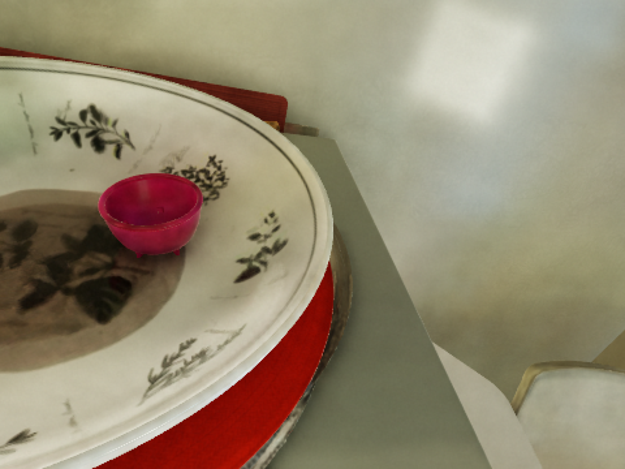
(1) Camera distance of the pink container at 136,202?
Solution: 0.287 m
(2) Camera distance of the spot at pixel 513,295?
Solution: 0.821 m
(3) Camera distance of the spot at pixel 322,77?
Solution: 0.502 m
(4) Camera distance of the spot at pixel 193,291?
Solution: 0.255 m
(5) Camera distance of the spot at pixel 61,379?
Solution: 0.198 m
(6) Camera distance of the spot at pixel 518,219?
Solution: 0.687 m
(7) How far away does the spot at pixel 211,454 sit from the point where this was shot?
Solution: 0.191 m
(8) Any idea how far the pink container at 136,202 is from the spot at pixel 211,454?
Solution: 0.173 m
